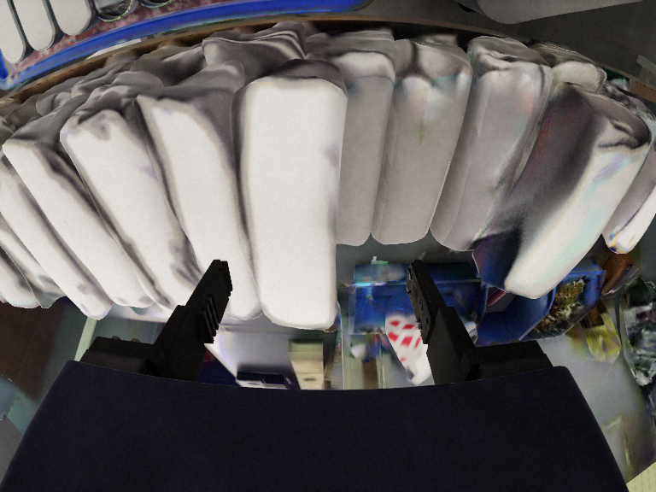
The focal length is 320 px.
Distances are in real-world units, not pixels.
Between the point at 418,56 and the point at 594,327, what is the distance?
0.648 m

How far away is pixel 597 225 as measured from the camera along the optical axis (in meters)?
0.199

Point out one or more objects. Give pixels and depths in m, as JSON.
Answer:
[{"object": "yellow plastic bag", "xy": [609, 350], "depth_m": 0.445}, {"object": "cream box", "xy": [303, 354], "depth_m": 0.650}, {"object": "wrapped packet", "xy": [272, 168], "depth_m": 0.157}]

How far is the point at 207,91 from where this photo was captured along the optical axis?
13.0 cm

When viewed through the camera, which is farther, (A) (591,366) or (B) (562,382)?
(A) (591,366)

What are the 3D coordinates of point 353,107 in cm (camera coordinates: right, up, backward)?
(1.7, 9.2, -20.2)

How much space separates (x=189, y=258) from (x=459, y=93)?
0.223 m

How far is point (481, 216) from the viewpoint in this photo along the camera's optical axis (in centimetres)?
26.2

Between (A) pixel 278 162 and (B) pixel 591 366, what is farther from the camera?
(B) pixel 591 366

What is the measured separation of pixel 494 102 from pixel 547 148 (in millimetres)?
51

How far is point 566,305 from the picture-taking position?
49.2 centimetres

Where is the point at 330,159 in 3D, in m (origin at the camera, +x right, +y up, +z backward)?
(0.001, 0.042, -0.152)

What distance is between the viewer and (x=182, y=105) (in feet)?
0.410

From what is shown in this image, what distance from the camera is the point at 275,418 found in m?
0.061

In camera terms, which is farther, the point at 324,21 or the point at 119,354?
the point at 324,21

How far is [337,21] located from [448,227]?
0.670ft

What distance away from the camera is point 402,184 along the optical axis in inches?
9.96

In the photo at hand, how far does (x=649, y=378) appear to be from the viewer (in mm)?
442
